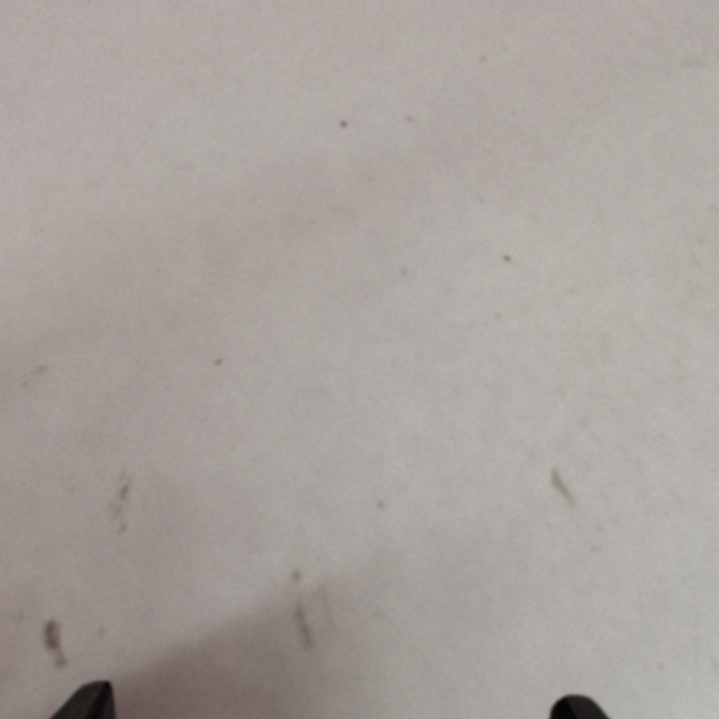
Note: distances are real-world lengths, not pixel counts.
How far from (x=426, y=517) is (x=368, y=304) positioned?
2.39 inches

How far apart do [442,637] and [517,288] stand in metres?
0.09

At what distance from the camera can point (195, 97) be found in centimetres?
25.3

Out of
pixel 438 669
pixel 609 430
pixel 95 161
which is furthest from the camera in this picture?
pixel 95 161

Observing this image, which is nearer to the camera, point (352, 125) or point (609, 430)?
point (609, 430)

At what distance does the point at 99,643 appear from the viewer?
0.17 metres

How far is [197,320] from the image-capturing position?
212mm

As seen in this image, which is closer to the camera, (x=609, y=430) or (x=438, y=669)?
(x=438, y=669)

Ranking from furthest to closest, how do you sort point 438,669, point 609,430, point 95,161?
point 95,161 > point 609,430 > point 438,669

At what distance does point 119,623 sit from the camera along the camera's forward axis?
0.17 m

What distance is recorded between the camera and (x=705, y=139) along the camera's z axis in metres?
0.24

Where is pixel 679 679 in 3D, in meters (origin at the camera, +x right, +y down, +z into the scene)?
(0.066, 0.067, 0.170)

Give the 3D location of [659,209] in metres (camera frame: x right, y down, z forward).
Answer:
(0.084, -0.043, 0.228)

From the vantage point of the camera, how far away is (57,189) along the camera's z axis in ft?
0.77

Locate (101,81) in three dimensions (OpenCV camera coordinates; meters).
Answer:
(-0.088, -0.095, 0.258)

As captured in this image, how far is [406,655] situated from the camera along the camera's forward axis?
0.17m

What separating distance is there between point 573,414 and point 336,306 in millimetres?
67

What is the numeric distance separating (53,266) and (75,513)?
0.250 feet

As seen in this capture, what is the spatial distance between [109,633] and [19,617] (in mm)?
22

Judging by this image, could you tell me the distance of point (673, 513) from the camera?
187mm

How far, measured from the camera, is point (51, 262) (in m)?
0.22

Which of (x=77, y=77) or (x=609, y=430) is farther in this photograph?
(x=77, y=77)
